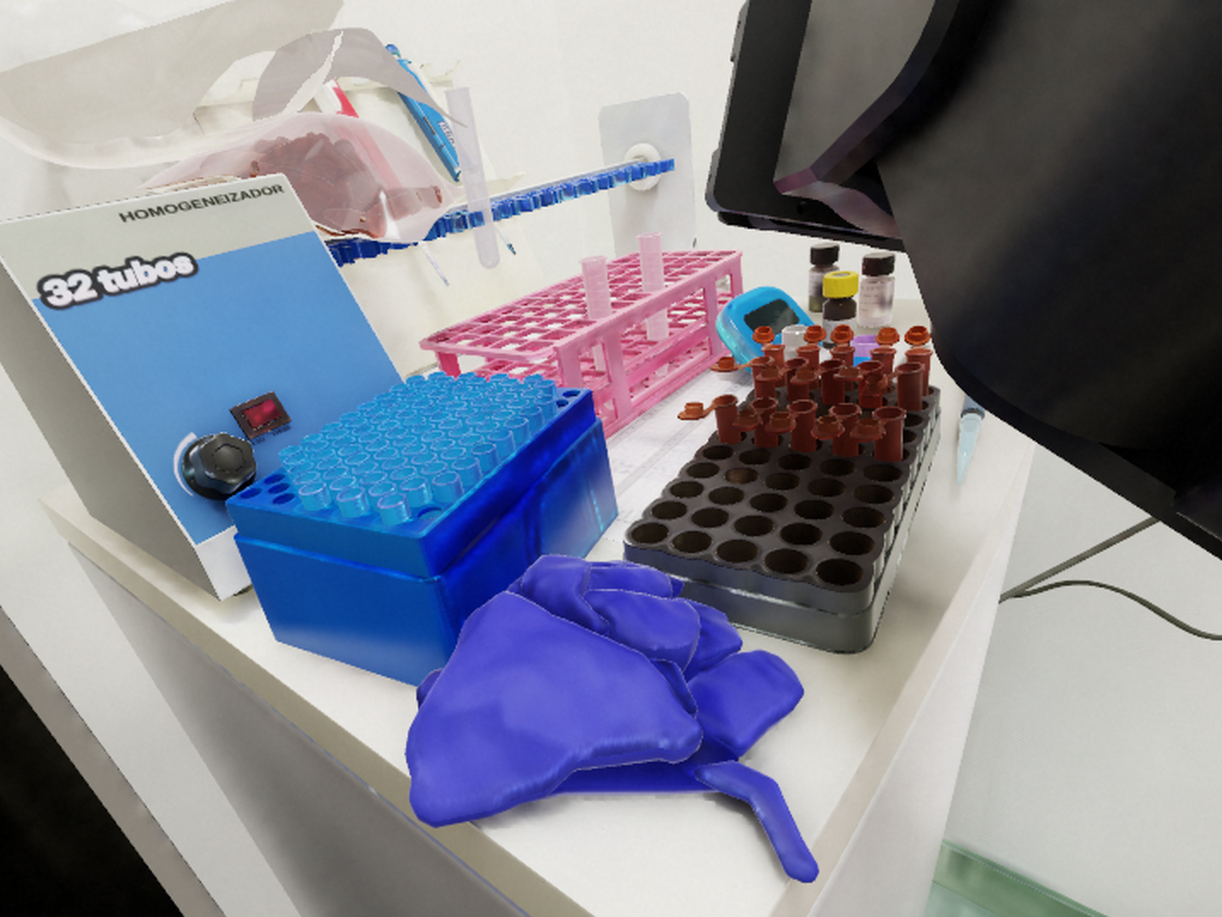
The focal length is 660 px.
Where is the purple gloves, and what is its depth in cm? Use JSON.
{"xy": [548, 678], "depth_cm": 19.0}
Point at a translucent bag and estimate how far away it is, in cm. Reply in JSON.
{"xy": [89, 111], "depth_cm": 32.5}
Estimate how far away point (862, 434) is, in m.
0.263
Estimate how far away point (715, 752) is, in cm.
18.9
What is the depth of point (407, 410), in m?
0.285
